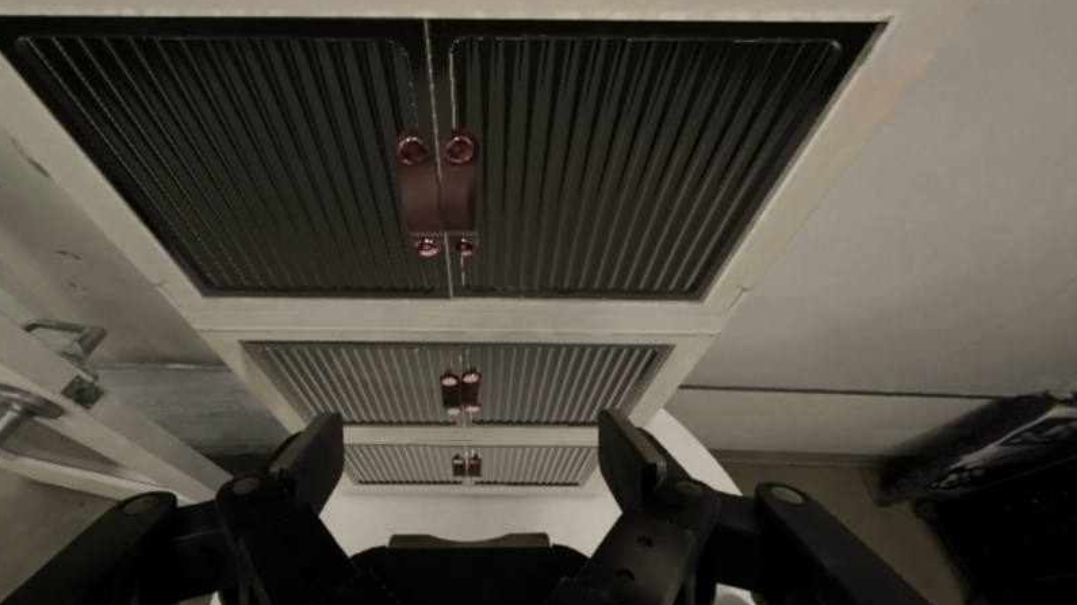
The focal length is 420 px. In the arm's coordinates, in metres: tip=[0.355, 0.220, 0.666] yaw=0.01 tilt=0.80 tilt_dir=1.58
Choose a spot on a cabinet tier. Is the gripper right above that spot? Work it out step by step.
Cabinet tier: pixel (533, 113)
Where the gripper would land: (480, 592)
Error right in the image ~ 0.029 m
Error up in the image ~ 0.139 m
Image right, in the arm's axes = (cos(yaw), sin(yaw)) = (cos(0.01), sin(0.01)) = (1.000, 0.010)
Image up, in the arm's axes = (-sin(yaw), cos(yaw)) = (-0.010, 1.000)
Move = error right * image right + error up * image up = 0.029 * (1.000, 0.010) + 0.139 * (-0.010, 1.000) = (0.028, 0.139) m
Target = tip + move = (0.355, 0.220) + (0.028, 0.139) = (0.383, 0.359) m
Length of the move = sqrt(0.028**2 + 0.139**2) = 0.142 m
Lined up (within 0.02 m)? 0.142 >= 0.02, so no
